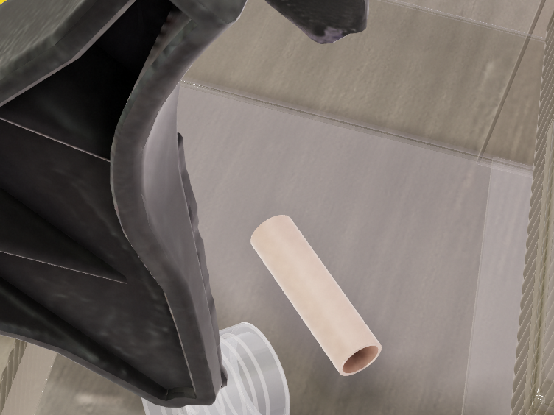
Input: Let me know the depth of the spot at pixel <12, 164>. No need to be exact. Say it as you would aloud.
Output: Twenty-two centimetres
Input: Can you tell me which is farther away, the spot at pixel <152, 302> or the spot at pixel <75, 79>?
Output: The spot at pixel <152, 302>
Input: What's the range from the camera to the spot at pixel <306, 15>? No need to be exact. Say it as you would aloud.
Output: Thirty-one centimetres
Input: What's the depth to the spot at pixel <158, 342>? No need to be exact. Say it as you would aloud.
Output: Twenty-five centimetres
Input: distance from the spot at pixel <12, 164> to the spot at pixel <306, 15>? No need to be exact. Say it as you would aloud.
Output: Eleven centimetres
